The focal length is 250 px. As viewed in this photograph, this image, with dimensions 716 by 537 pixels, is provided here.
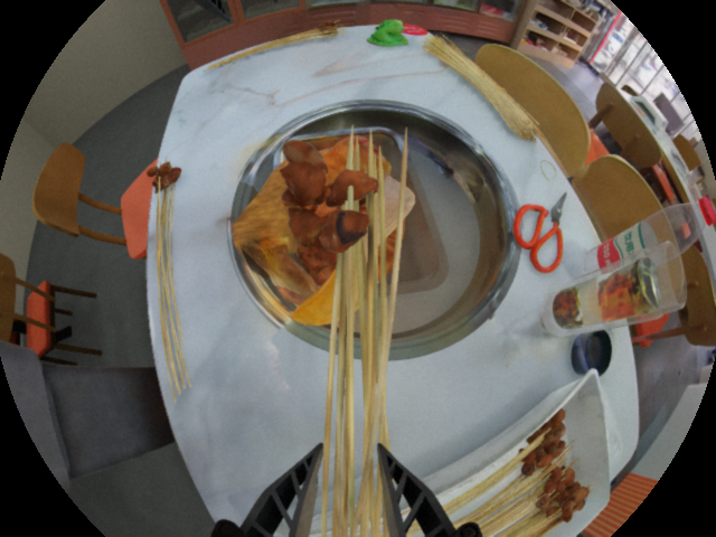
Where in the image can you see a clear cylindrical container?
[631,302]

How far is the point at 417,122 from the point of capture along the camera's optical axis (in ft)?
1.205

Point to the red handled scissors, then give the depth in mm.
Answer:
(544,213), 288 mm

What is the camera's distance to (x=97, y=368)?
166mm

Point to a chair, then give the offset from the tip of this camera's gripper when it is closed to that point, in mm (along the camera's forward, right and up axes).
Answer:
(131, 209), offset (561, -843, 306)

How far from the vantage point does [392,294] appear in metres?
0.111

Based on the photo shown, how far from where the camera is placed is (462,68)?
376 mm

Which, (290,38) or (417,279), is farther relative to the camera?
(290,38)

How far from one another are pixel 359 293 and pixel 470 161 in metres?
0.349

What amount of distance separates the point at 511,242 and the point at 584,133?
1.100 ft

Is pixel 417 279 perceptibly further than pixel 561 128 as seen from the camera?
No

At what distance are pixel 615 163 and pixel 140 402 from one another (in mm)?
878

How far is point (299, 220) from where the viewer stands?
130mm

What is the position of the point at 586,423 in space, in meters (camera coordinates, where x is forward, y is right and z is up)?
(0.179, 0.283, -0.192)

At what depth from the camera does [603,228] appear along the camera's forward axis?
40.7 centimetres

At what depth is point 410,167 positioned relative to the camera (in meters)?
0.325

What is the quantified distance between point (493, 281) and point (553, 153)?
40.5 centimetres

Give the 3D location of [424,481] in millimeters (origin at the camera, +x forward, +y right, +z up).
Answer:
(192, 69, -221)

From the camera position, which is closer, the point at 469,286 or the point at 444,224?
the point at 469,286

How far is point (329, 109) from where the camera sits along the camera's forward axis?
0.351m
